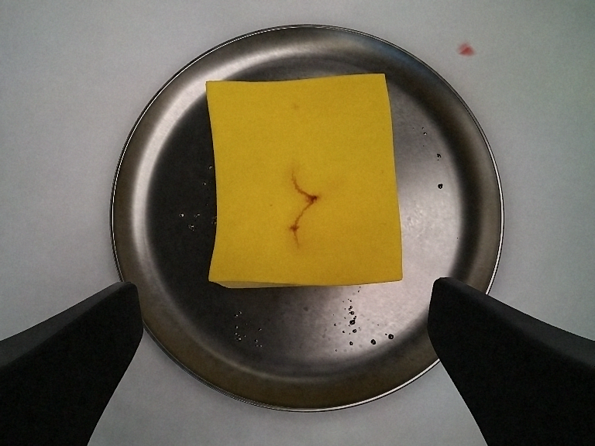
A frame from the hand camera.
Looking at this photo, what's the depth of the yellow sponge? approximately 19.3 cm
How much is the width of the yellow sponge? approximately 9.7 cm
